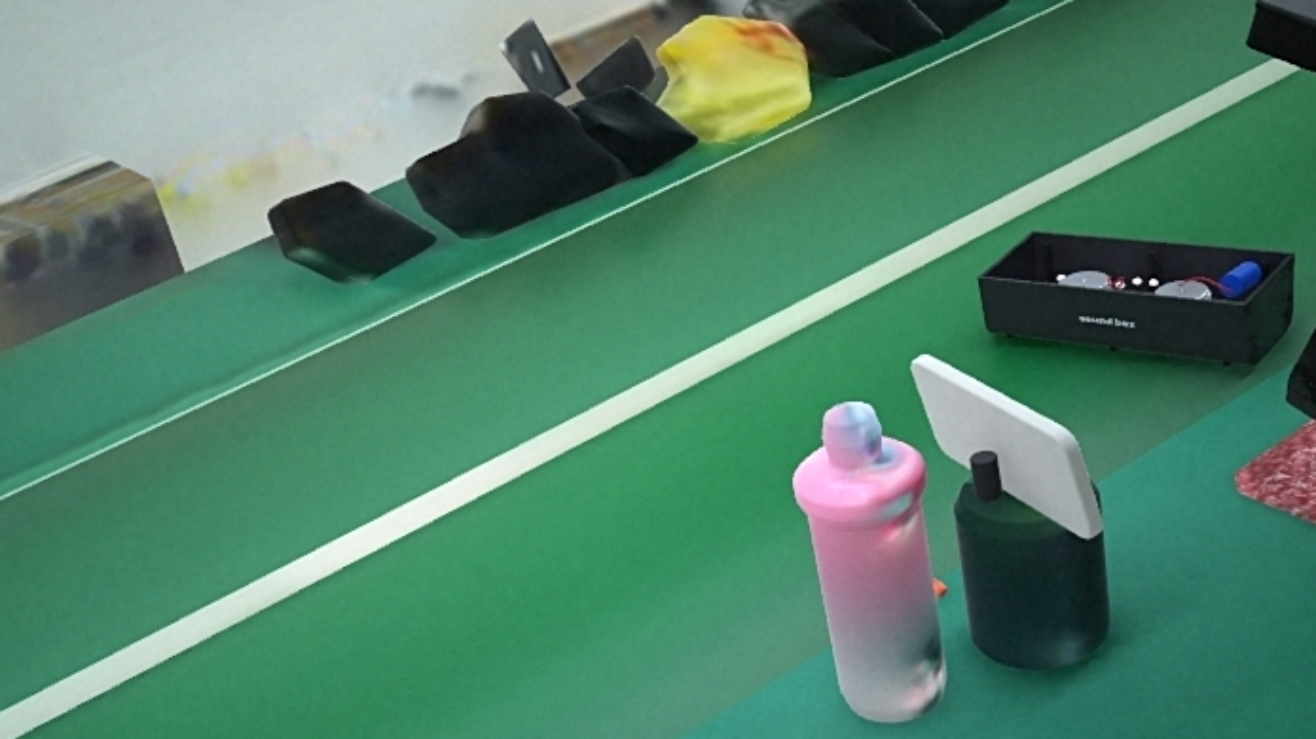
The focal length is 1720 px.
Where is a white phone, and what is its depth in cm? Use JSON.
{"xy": [994, 448], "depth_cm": 102.0}
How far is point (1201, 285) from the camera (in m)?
1.35
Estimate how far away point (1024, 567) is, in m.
1.02
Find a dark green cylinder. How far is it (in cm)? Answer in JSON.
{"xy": [1057, 584], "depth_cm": 102.7}
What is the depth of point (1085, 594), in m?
1.04
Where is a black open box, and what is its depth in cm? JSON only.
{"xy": [1123, 279], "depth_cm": 137.3}
